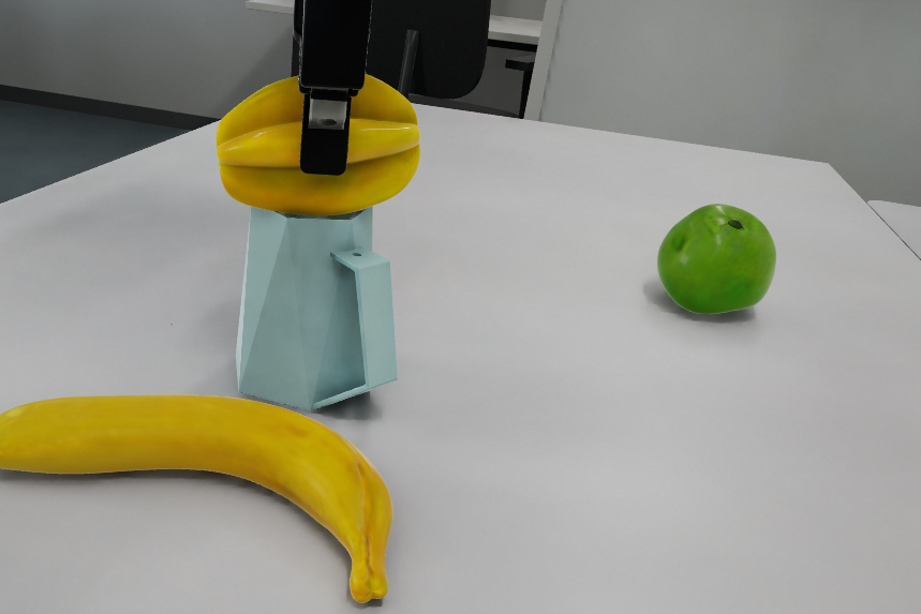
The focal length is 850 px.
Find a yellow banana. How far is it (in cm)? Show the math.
Location: (110, 431)
Endpoints: (37, 400), (390, 530)
Apparent size = √((390 - 37)² + (530 - 400)²) = 376 px
Actual size ≈ 16.9 cm
Distance from the camera = focal length × actual size / apparent size = 850 × 16.9 / 376 = 38.2 cm
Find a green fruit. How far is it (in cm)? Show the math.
Location: (721, 257)
Endpoints: (716, 203), (716, 313)
Apparent size = 313 - 203 = 110 px
Actual size ≈ 8.2 cm
Distance from the camera = focal length × actual size / apparent size = 850 × 8.2 / 110 = 63.4 cm
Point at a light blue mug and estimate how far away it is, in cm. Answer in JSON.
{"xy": [333, 311], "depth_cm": 44.5}
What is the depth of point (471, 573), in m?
0.353
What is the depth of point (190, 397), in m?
0.394
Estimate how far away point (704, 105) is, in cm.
168.5
